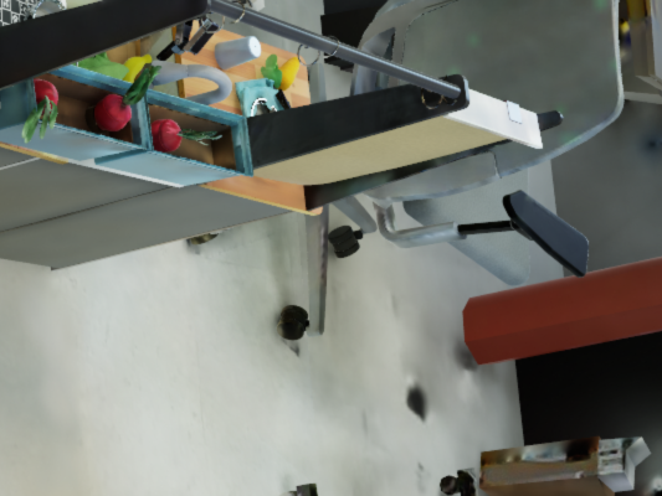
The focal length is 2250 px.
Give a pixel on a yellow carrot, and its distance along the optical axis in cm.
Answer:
(285, 71), 390.8 cm

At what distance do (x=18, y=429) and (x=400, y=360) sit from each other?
1448 mm

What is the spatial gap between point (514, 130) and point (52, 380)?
1069 mm

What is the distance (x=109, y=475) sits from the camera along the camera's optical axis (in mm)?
4255

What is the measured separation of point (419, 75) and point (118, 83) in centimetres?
43.9

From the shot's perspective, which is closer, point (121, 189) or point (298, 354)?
point (121, 189)

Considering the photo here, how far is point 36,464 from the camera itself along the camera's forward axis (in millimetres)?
4075

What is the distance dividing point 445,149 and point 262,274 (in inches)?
46.47

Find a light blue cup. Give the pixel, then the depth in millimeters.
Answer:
(244, 47), 3754 millimeters

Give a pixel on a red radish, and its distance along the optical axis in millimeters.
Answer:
(45, 99), 3076 millimeters

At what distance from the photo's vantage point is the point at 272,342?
4.838 m

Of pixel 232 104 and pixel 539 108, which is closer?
pixel 232 104

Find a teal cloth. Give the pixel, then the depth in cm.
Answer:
(263,89), 385.7 cm

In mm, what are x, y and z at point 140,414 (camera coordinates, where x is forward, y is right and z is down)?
(4378, -370, 325)

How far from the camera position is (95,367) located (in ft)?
14.048

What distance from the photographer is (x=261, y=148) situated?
358.5cm

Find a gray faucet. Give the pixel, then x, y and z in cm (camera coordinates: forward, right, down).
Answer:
(173,71), at (336.8, -23.6, -26.5)

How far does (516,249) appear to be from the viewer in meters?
4.752

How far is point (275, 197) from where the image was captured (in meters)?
3.854

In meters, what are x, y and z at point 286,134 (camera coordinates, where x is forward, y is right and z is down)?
(3.562, -0.071, -0.180)

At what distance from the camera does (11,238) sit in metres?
3.919

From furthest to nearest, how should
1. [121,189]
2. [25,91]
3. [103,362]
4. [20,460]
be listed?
[103,362]
[20,460]
[121,189]
[25,91]
